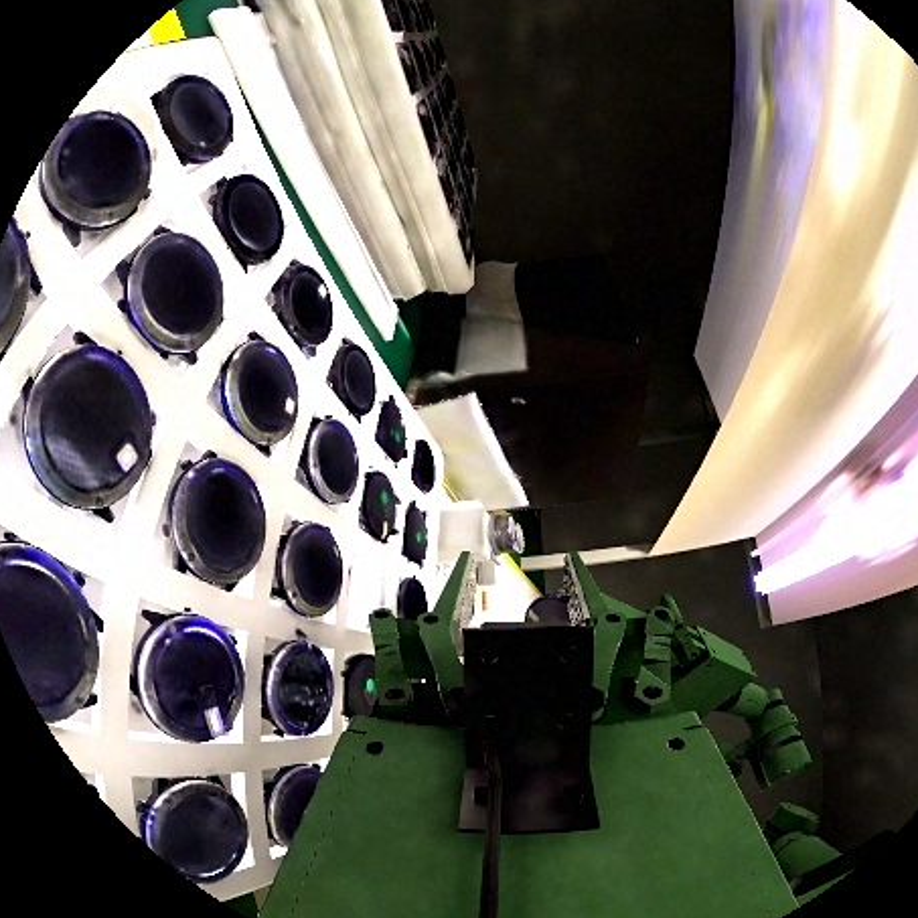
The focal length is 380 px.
The remaining forward travel before the fingers are even with the tray located at column 369, row 51 is 0.009 m.
The remaining forward travel before the fingers are even with the surface at column 369, row 384 is 0.060 m.
The remaining forward travel before the fingers are even with the surface at column 613, row 386 is 0.223 m.
The remaining forward travel before the fingers are even with the surface at column 592, row 388 is 0.226 m.
Before approaching the tray located at column 369, row 51, the arm must first move 0.118 m to the left and 0.384 m up.
From the hand's current position, the surface at column 592, row 388 is to the right.
Pointing the fingers straight at the surface at column 613, row 386 calls for a shift of 0.109 m to the right and 0.109 m up.
